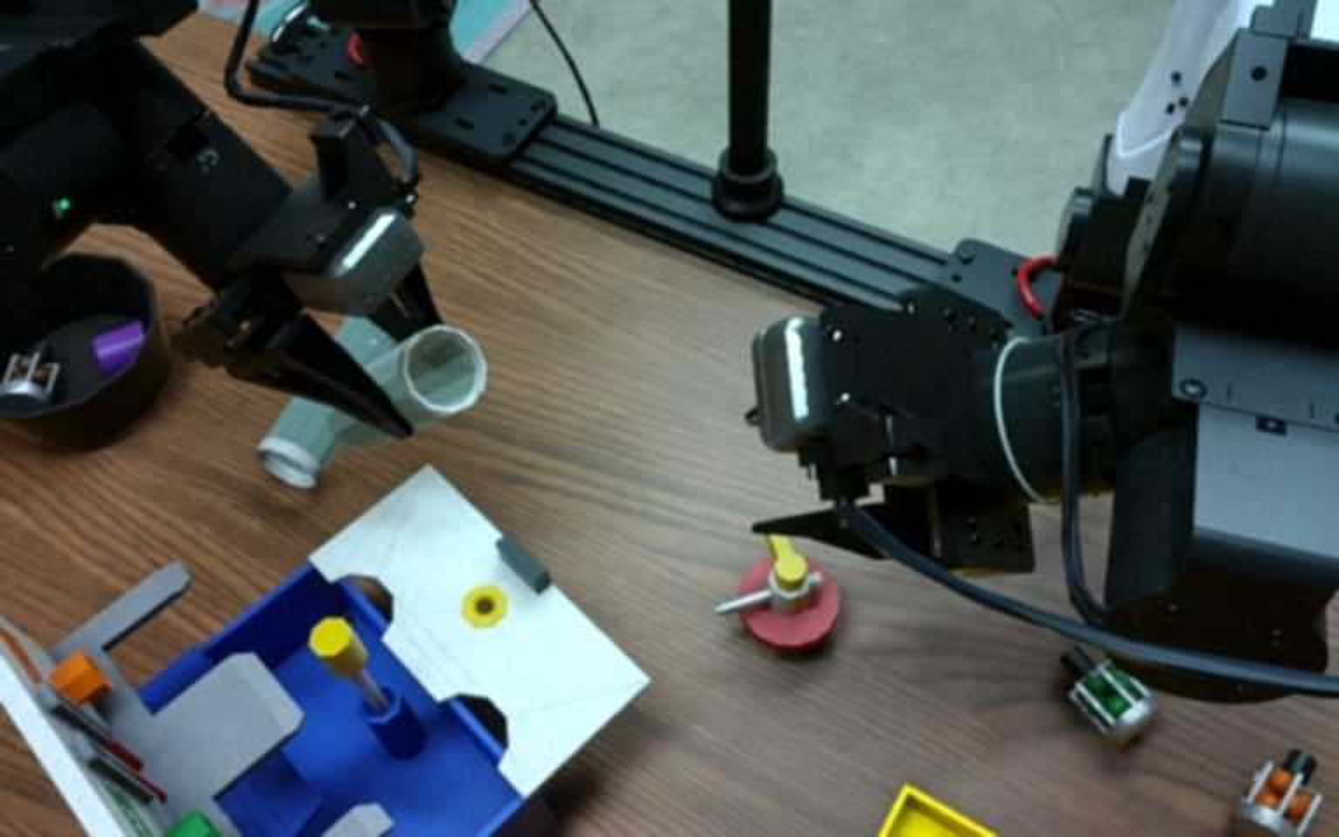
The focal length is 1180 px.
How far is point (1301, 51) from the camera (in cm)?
30.7
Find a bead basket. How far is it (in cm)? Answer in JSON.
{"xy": [1291, 815], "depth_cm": 54.0}
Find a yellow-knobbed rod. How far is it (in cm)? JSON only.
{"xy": [337, 639], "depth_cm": 50.0}
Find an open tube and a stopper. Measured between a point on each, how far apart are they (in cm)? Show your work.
Open tube: pixel (464, 381), depth ≈ 54.3 cm
Stopper: pixel (802, 590), depth ≈ 59.0 cm
Offset across the image ≈ 19.1 cm
Depth offset = 59.0 - 54.3 = 4.7 cm
Total distance = sqrt(offset across the image^2 + depth offset^2) = sqrt(19.1^2 + 4.7^2) = 19.7 cm
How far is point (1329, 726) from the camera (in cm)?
58.6
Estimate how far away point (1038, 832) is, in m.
0.565
